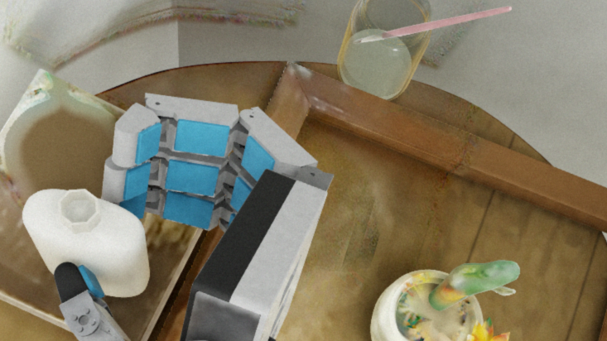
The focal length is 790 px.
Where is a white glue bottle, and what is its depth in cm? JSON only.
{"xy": [86, 232], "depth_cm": 45.1}
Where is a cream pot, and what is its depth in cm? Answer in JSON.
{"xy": [438, 328], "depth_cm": 63.1}
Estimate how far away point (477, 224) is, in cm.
74.7
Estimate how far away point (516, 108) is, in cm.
119.3
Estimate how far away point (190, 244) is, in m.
0.592
